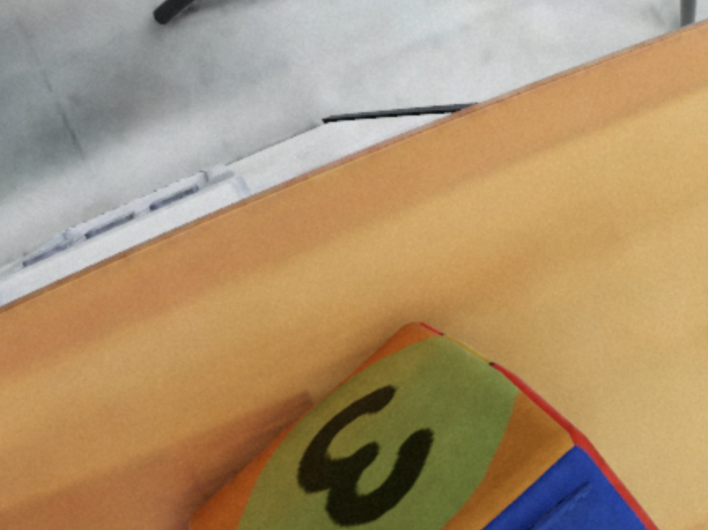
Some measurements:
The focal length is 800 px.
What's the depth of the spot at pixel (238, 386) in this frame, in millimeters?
approx. 185 millimeters

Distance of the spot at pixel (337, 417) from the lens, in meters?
approx. 0.173 meters

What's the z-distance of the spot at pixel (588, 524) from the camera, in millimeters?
approx. 117 millimeters

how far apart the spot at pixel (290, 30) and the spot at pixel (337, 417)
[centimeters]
approx. 61.8 centimeters

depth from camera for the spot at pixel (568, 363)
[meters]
approx. 0.203 meters

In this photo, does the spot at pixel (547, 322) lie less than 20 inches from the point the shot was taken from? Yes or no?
yes

